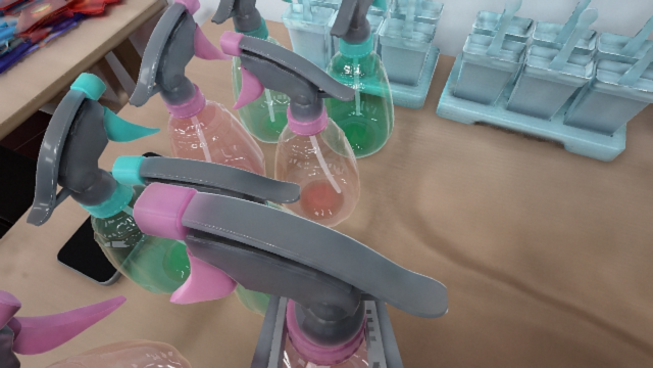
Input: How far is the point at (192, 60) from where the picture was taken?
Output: 51.5 cm.
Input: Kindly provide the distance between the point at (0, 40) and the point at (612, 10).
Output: 82.5 cm.
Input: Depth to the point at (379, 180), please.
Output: 37.7 cm.
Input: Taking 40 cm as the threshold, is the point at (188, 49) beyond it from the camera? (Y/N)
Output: N.
